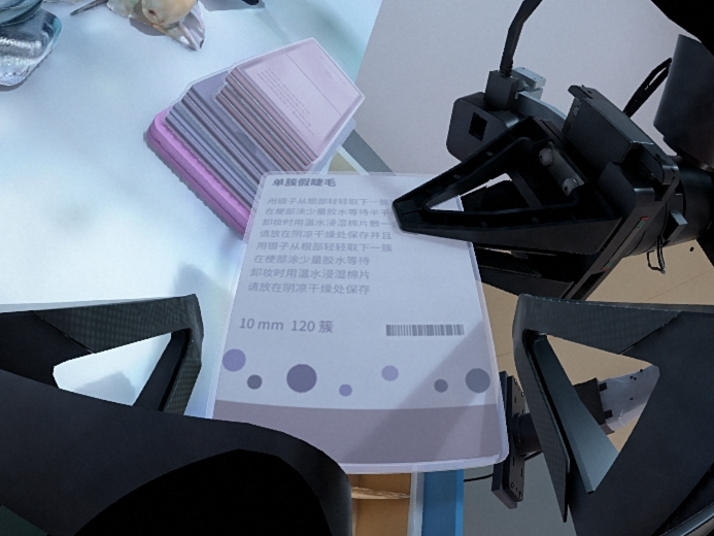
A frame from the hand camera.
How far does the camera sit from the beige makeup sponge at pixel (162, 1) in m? roughly 0.177 m
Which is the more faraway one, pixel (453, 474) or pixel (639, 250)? pixel (453, 474)
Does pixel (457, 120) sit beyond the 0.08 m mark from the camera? yes
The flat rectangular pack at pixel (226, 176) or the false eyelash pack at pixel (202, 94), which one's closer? the false eyelash pack
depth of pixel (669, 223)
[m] roughly 0.125 m
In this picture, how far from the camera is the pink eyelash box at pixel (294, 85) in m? roughly 0.196 m
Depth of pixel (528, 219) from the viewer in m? roughly 0.117 m
